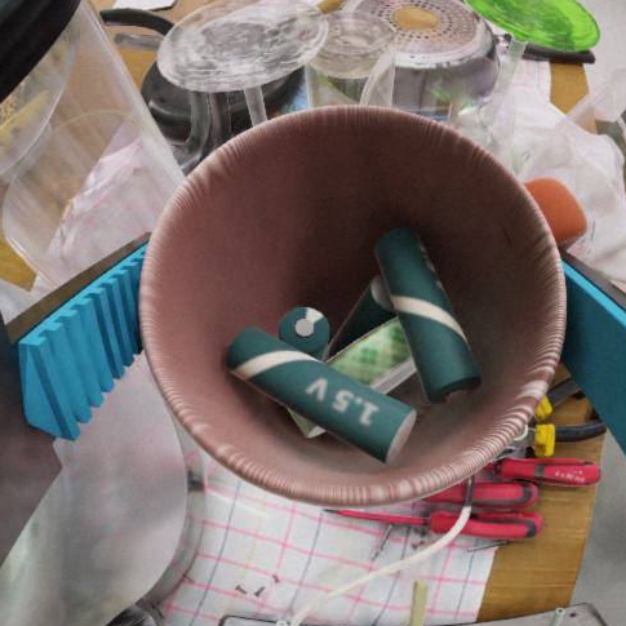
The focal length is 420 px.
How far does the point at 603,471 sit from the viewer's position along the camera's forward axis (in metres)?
0.548

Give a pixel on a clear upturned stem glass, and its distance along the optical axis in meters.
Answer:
(209, 35), 0.137 meters

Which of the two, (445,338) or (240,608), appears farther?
(240,608)

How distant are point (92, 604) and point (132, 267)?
168mm

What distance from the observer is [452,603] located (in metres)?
0.237

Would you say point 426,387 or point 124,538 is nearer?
point 426,387

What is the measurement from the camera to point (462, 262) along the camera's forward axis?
107mm

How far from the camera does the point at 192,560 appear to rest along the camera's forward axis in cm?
26.0

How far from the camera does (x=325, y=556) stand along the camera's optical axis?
0.257 metres

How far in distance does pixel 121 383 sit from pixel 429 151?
0.204m

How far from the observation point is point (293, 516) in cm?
26.7

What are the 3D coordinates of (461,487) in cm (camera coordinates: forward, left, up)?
(25.1, -9.7, -11.8)

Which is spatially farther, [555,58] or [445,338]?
[555,58]

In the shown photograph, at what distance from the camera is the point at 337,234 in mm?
127

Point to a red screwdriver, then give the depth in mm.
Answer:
(502, 528), 234 mm

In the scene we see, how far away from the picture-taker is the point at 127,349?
0.069 metres

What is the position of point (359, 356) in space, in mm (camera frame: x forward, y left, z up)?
(101, -11, -11)

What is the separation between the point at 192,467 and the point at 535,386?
0.272m

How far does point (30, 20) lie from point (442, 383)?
0.603ft
